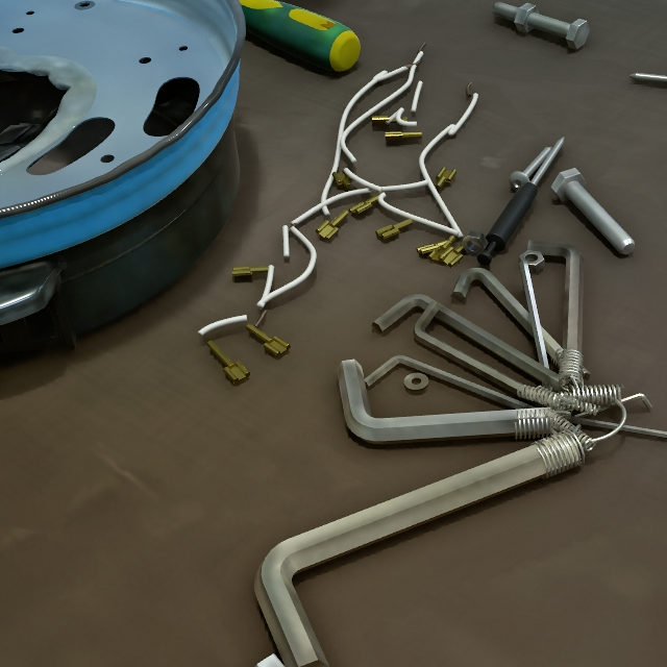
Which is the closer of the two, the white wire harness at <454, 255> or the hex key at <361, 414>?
The hex key.

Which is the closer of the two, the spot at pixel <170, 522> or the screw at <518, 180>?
The spot at pixel <170, 522>.

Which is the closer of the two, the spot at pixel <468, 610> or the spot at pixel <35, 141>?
The spot at pixel <468, 610>.

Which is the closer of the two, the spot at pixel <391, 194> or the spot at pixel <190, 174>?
The spot at pixel <190, 174>.

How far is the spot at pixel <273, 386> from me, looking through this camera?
43.0cm.

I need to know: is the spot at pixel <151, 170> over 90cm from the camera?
No.

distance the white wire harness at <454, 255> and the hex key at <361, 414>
10.2cm.

